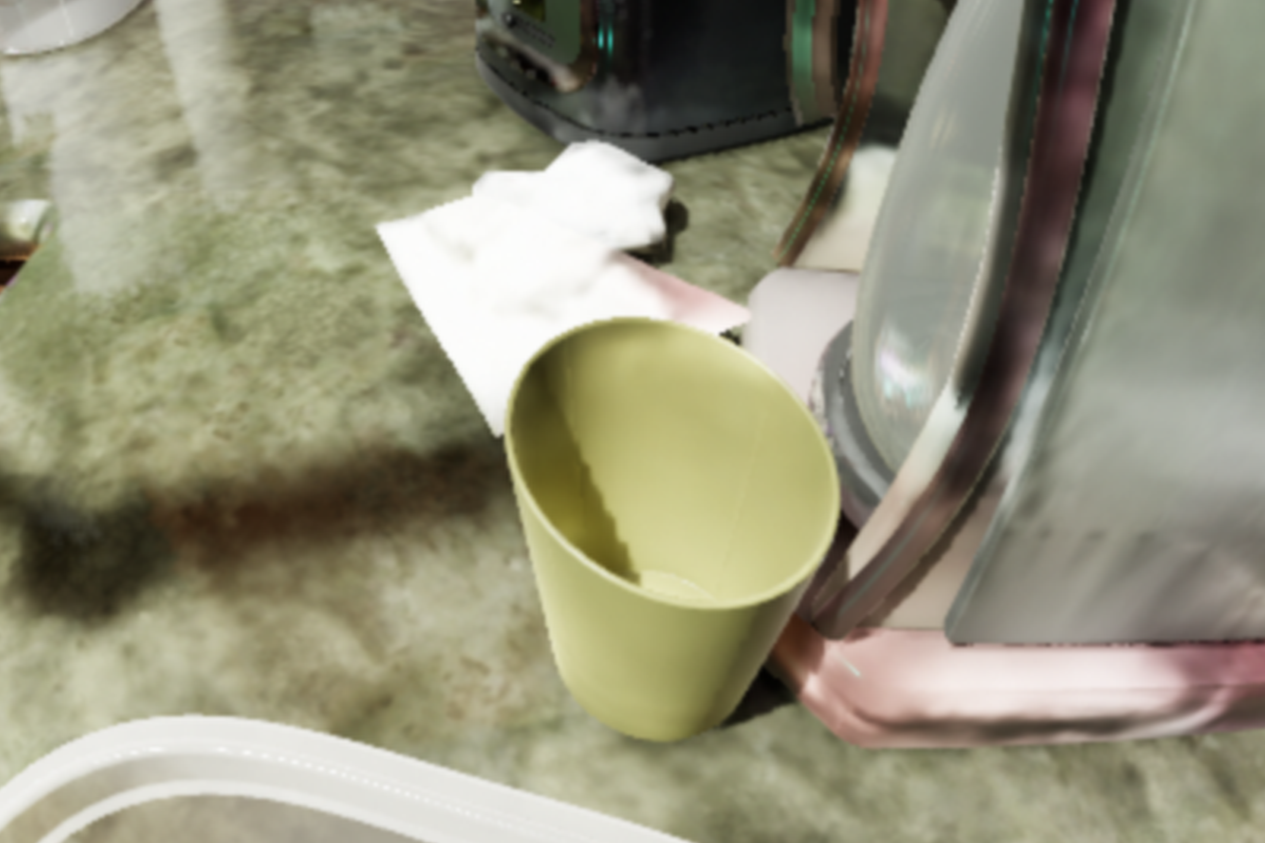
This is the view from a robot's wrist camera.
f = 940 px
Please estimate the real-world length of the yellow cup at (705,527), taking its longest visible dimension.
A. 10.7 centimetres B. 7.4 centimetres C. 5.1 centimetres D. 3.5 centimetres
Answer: A
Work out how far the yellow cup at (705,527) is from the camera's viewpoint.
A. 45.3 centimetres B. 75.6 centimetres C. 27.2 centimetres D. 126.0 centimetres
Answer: C
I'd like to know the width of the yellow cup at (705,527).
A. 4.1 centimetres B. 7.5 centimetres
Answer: B
